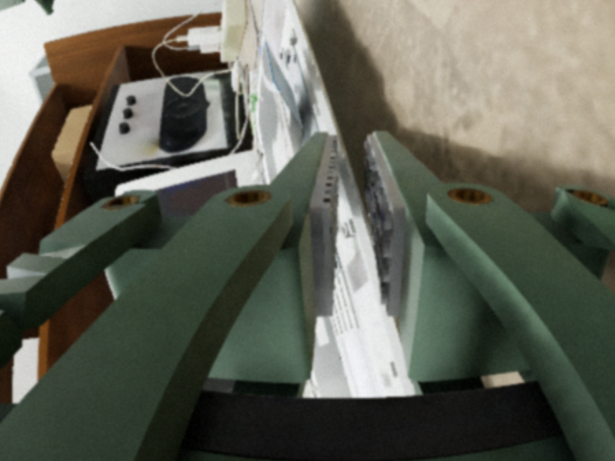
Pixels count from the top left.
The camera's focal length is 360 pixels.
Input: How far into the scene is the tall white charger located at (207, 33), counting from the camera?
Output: about 0.584 m
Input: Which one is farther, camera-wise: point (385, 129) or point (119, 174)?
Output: point (119, 174)
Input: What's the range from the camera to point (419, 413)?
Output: about 0.020 m
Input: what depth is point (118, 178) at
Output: about 0.524 m
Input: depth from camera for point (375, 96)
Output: about 0.147 m
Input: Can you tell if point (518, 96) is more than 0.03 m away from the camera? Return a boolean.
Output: true
